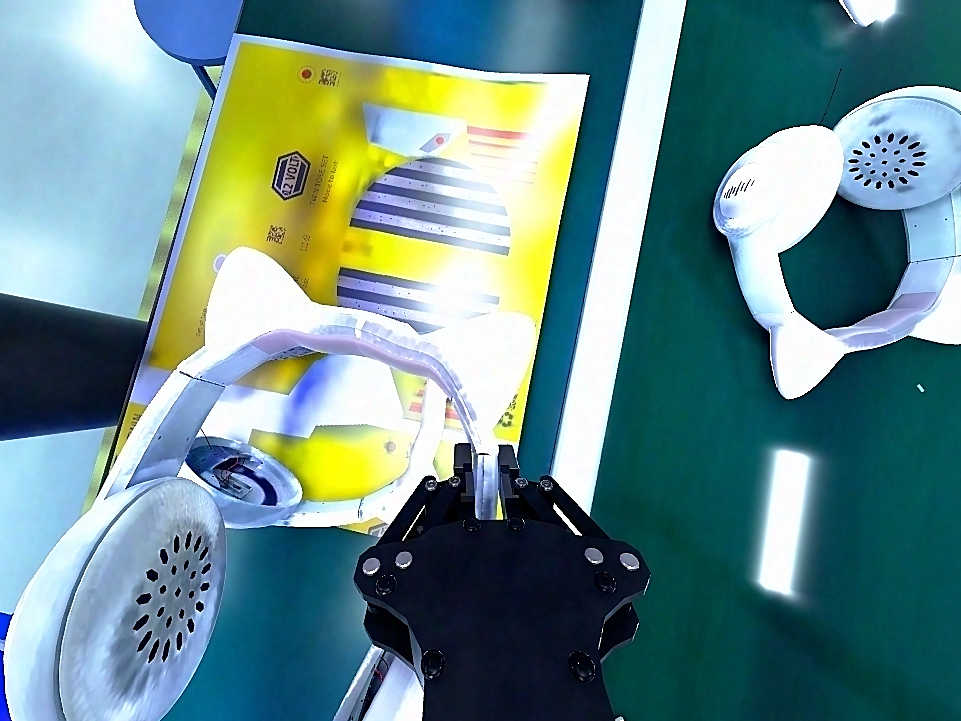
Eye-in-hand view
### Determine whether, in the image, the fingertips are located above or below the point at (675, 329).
Below.

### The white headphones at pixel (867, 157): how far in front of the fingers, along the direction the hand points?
~19.6 cm.

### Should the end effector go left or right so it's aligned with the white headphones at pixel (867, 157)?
Right.

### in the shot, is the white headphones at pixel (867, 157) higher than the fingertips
Yes.

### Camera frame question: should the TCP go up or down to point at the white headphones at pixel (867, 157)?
Up.

